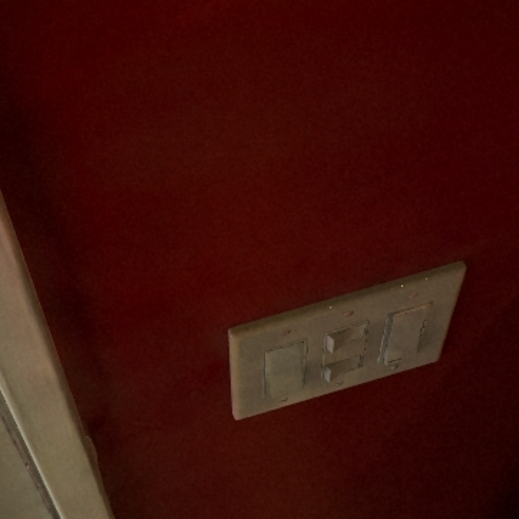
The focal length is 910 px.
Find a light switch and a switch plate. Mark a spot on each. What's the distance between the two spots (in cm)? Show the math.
Light switch: at (410, 324), depth ~ 65.9 cm
Switch plate: at (243, 344), depth ~ 62.5 cm
Gap in the image plane ~ 12.6 cm
Depth gap = 65.9 - 62.5 = 3.4 cm
Total distance = sqrt(gap in the image plane**2 + depth gap**2) = sqrt(12.6**2 + 3.4**2) = 13.1 cm
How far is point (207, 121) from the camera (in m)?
0.464
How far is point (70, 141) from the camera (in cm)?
45.1
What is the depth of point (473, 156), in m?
0.542
